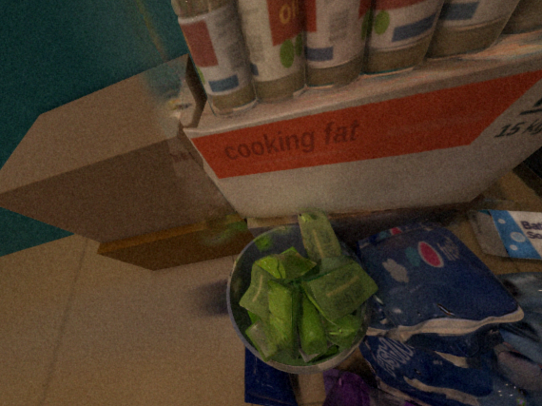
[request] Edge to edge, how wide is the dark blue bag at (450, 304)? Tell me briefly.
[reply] Just about 132 mm.
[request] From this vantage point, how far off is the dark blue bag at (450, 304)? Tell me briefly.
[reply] Estimated at 215 mm.
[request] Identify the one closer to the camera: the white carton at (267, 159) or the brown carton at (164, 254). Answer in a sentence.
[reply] The white carton is the nearer one.
